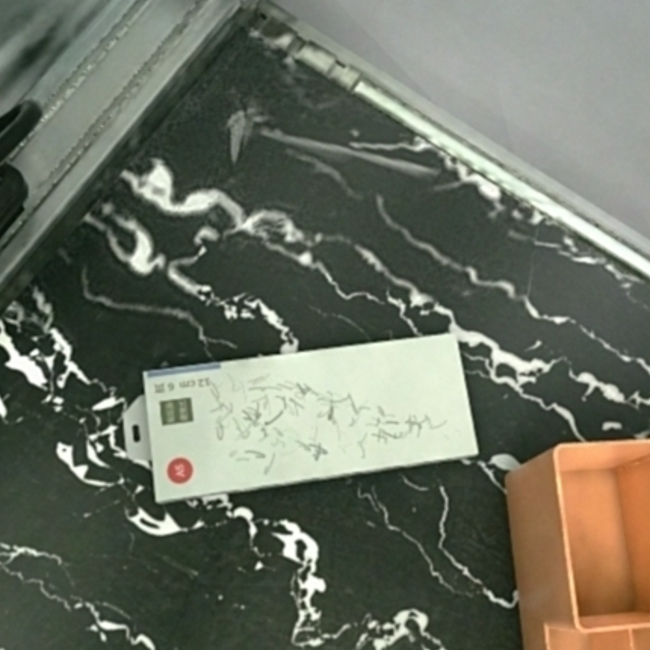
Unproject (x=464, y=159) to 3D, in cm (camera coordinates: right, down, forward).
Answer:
(8.8, -10.4, 54.7)

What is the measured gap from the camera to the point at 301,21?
595 millimetres

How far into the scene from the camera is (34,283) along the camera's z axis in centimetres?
49.3

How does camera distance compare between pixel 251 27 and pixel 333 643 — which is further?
pixel 251 27

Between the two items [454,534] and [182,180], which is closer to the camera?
[454,534]

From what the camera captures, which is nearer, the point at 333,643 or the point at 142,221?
the point at 333,643

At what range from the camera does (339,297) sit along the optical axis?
501 millimetres

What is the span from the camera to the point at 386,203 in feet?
1.710

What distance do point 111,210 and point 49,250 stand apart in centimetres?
4.3

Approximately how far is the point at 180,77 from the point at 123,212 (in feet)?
0.332

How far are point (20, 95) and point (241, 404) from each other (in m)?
0.229

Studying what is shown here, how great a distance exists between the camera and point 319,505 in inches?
18.30

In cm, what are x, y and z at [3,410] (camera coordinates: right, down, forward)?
(-17.1, 4.6, 47.1)

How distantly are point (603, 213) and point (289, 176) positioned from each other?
0.692ft

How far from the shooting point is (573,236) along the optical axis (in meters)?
0.522

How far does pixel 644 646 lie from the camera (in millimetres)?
416

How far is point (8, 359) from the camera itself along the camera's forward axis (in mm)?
479
